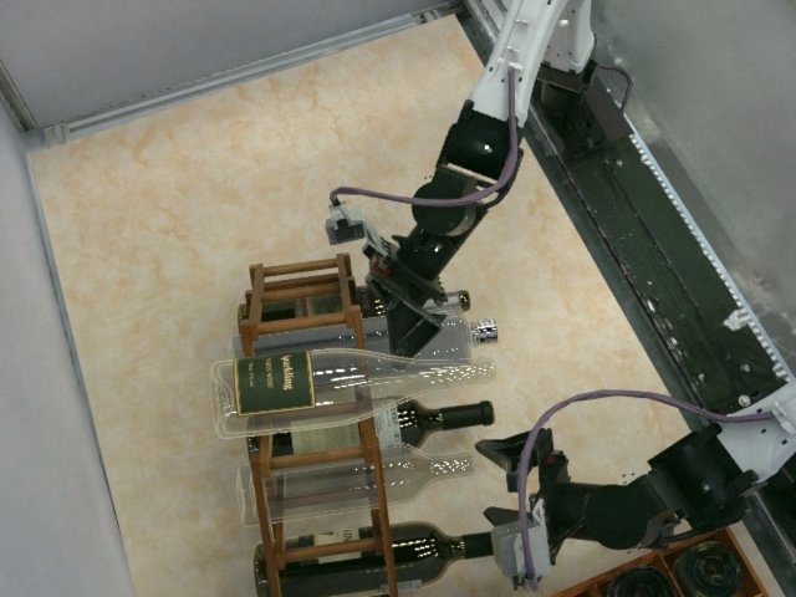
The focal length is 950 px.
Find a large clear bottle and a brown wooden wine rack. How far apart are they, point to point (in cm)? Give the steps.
Large clear bottle: pixel (260, 409), depth ≈ 95.5 cm
Brown wooden wine rack: pixel (274, 560), depth ≈ 97.5 cm
Offset across the image ≈ 15.8 cm
Depth offset = 97.5 − 95.5 = 2.0 cm
Distance = √(offset across the image² + depth offset²) = √(15.8² + 2.0²) = 15.9 cm
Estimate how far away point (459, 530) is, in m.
1.149
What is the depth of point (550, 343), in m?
1.263
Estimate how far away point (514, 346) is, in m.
1.262
